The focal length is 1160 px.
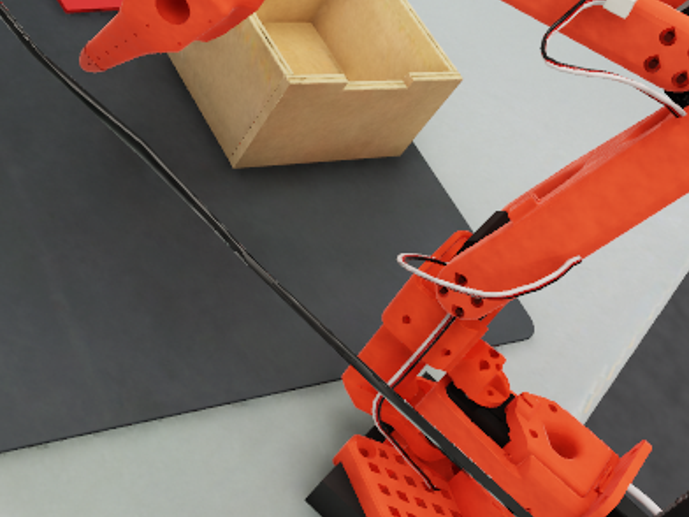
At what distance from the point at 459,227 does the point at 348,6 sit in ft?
0.504

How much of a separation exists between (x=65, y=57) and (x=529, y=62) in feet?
1.219

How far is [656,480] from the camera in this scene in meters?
1.813

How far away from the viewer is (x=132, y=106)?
2.059 feet

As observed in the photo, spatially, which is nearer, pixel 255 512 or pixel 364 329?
pixel 255 512

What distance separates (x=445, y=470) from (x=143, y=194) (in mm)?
207

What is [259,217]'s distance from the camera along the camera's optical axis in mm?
617

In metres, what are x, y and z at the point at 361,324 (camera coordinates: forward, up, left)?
(0.600, -0.034, -0.008)

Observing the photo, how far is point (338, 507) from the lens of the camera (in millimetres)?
503

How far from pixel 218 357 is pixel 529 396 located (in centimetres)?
14.5

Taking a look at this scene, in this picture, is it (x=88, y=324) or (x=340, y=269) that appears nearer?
(x=88, y=324)

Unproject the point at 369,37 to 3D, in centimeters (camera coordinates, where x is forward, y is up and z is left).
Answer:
(71.2, 13.2, -1.4)

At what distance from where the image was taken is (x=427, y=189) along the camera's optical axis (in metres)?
0.703

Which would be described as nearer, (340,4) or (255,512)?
(255,512)

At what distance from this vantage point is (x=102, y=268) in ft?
1.779

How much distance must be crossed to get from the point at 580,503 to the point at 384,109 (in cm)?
26.6

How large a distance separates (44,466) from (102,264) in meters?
0.117

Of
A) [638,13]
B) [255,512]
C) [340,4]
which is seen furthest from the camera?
[340,4]

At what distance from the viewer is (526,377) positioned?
63.8 centimetres

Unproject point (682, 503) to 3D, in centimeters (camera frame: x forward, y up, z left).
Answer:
(50.9, -10.7, -14.6)

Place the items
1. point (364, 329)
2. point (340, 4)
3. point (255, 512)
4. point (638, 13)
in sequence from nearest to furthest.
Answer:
point (638, 13) < point (255, 512) < point (364, 329) < point (340, 4)

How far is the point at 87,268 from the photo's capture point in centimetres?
53.8

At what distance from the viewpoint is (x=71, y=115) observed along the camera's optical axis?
0.601m
